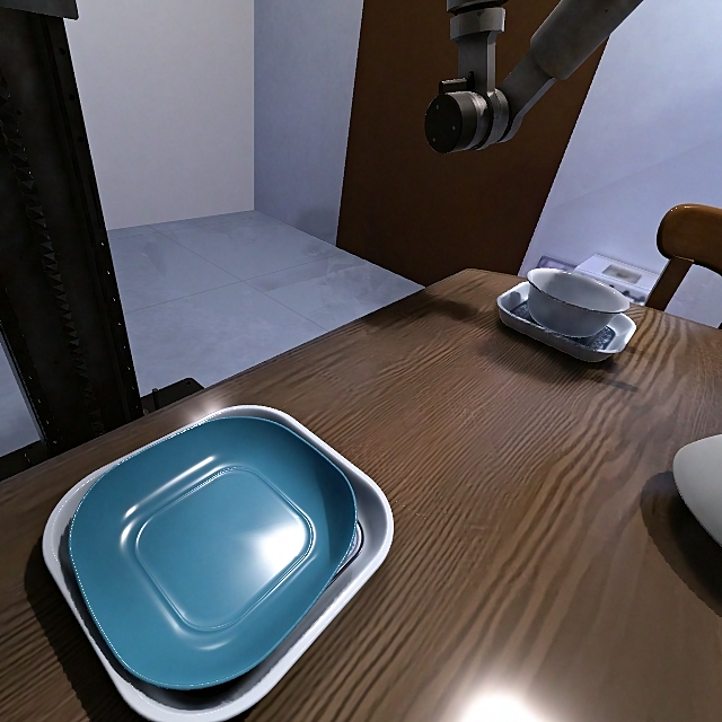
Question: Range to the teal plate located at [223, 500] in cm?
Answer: 24.7

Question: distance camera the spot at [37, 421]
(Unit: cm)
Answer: 58.6

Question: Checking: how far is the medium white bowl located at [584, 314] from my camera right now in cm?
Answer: 45.9

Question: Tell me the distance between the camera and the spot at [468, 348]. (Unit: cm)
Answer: 45.6

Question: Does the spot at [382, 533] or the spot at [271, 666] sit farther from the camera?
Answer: spot at [382, 533]

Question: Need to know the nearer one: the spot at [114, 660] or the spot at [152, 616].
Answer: spot at [114, 660]

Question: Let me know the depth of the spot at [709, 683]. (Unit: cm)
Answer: 21.3

